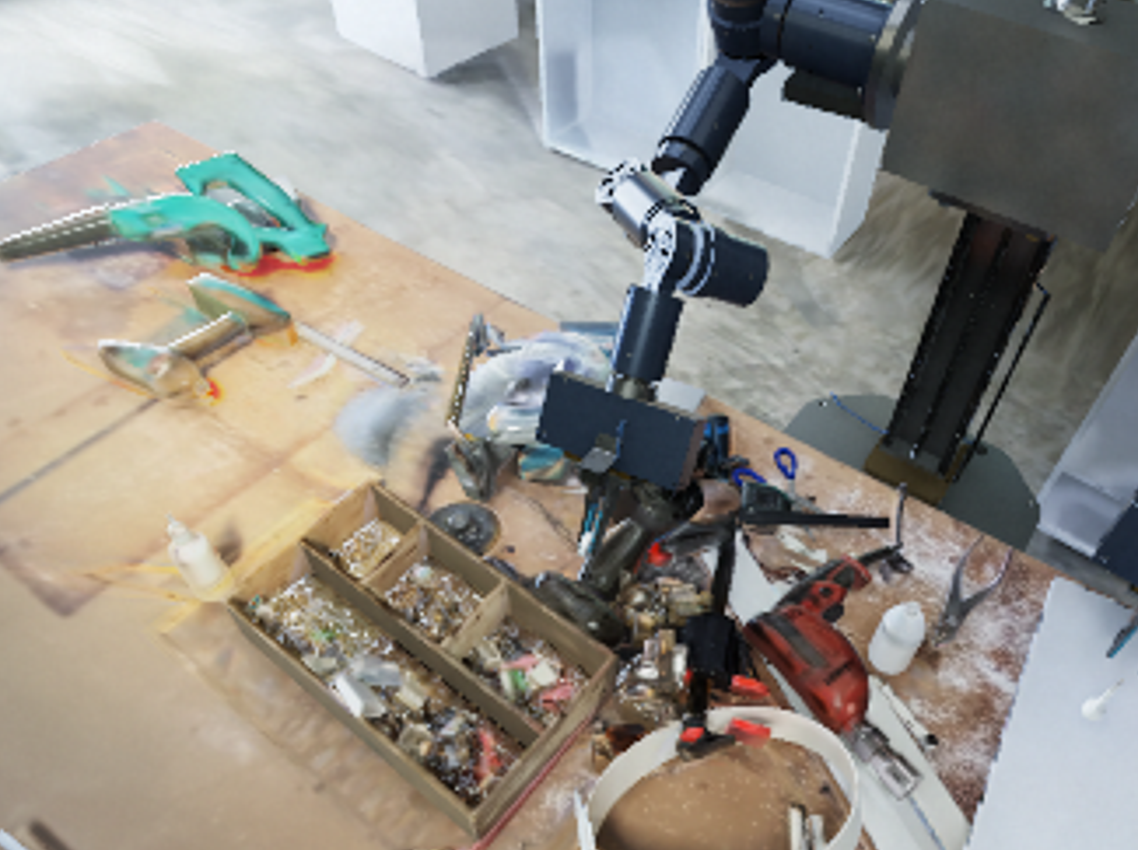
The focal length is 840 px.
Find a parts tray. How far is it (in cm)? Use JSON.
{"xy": [365, 599], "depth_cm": 92.0}
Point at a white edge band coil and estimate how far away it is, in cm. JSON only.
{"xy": [842, 848], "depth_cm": 72.1}
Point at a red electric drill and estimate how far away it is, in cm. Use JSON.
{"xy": [821, 655], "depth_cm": 90.8}
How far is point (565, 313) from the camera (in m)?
2.594
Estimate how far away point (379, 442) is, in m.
1.150
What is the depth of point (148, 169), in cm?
153.7
